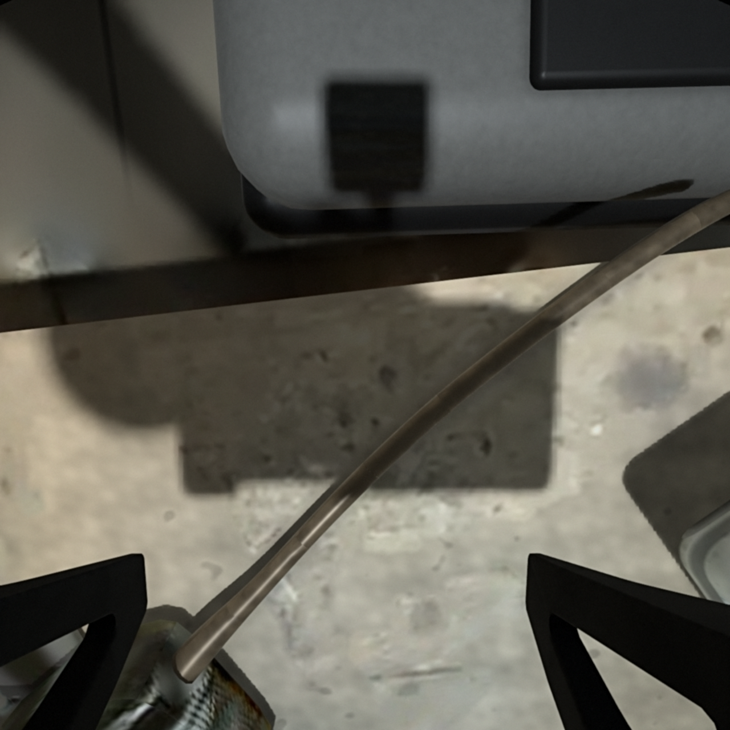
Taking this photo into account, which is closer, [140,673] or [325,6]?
[140,673]

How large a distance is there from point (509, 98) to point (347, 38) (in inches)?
2.81

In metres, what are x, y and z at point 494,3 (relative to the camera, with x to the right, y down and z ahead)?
(0.053, -0.148, 0.204)

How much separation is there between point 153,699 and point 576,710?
142mm

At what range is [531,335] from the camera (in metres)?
0.18

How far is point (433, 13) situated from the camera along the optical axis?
204 millimetres

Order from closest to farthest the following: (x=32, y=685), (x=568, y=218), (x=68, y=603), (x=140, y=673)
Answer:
(x=68, y=603)
(x=140, y=673)
(x=32, y=685)
(x=568, y=218)

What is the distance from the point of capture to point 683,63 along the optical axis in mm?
203

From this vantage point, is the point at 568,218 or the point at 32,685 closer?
the point at 32,685

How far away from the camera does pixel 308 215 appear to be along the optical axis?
0.994 ft

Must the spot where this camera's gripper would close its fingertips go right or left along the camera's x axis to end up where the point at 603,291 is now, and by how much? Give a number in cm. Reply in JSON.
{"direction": "right", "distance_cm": 9.2}

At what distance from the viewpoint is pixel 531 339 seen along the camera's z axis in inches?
7.13

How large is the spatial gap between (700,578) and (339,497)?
117 millimetres

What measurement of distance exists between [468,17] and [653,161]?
0.343ft

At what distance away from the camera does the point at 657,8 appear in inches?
7.87

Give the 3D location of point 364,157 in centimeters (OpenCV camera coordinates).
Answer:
(0.0, -9.2, 22.1)

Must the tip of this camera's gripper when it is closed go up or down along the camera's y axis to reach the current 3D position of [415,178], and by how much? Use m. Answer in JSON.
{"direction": "up", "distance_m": 0.137}

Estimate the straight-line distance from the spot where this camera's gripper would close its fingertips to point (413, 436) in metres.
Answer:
0.07

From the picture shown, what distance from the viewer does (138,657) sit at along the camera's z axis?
180 mm

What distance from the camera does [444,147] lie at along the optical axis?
21.9cm

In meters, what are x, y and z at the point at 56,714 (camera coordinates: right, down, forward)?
(-0.056, 0.063, 0.090)

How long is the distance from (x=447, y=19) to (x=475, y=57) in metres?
0.02

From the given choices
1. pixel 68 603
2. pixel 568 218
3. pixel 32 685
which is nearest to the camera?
pixel 68 603

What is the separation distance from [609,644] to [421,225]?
0.27 metres

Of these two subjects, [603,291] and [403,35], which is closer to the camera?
[603,291]

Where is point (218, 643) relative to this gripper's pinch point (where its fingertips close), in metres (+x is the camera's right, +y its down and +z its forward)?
(-0.047, 0.052, 0.066)

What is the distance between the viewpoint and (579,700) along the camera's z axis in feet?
0.30
